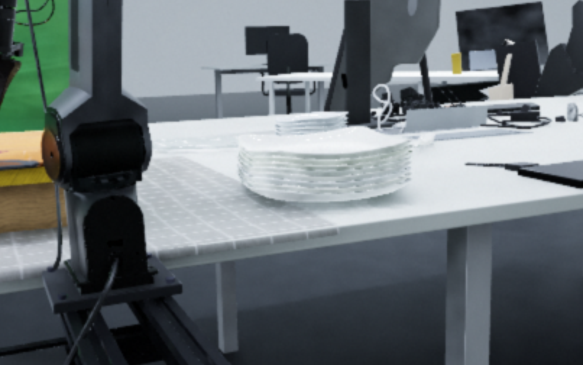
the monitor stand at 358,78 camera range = 187.8 cm
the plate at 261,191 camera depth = 100.3 cm
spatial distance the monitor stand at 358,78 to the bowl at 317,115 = 53.8 cm
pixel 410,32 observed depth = 208.0 cm
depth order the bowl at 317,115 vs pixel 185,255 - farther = The bowl at 317,115
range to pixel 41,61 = 135.5 cm
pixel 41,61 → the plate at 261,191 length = 61.8 cm
